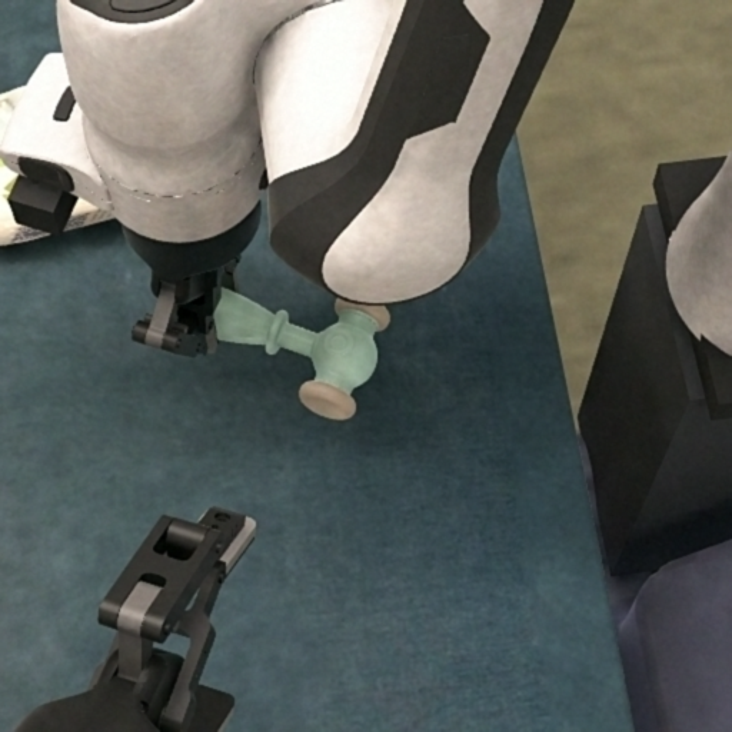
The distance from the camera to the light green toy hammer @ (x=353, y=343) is 99.7 cm.
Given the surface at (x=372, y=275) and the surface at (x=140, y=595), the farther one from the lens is the surface at (x=372, y=275).
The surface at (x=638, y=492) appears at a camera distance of 124.8 cm.
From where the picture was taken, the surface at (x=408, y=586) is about 101.6 cm away.
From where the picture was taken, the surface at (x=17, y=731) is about 61.7 cm away.
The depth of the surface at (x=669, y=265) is 108.3 cm.
